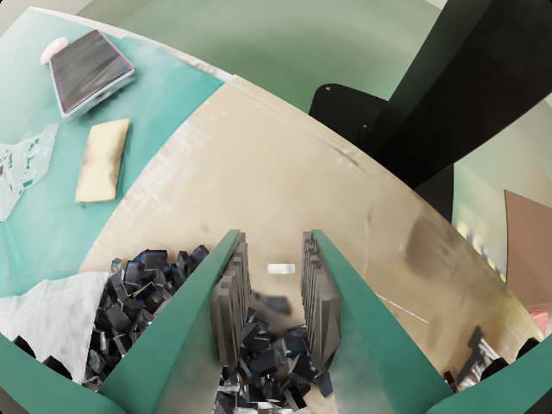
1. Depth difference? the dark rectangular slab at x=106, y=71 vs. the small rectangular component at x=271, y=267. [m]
0.034 m
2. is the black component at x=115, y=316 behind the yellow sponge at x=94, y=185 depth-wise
No
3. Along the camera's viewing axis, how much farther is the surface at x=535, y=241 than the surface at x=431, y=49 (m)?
0.629 m
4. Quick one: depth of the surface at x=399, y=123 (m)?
0.336 m
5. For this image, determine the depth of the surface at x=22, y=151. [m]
0.139 m
